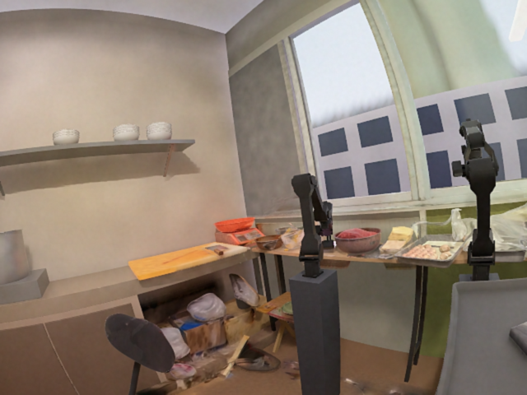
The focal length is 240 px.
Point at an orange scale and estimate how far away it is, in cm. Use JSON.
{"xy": [240, 230], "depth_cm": 162.5}
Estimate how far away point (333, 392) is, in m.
0.878
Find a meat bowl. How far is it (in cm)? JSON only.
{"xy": [360, 243], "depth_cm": 103.0}
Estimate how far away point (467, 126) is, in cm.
51.8
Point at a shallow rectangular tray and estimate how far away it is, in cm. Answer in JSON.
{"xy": [427, 261], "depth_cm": 70.7}
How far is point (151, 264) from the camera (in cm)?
123.4
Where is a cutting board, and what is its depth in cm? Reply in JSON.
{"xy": [153, 270], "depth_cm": 111.0}
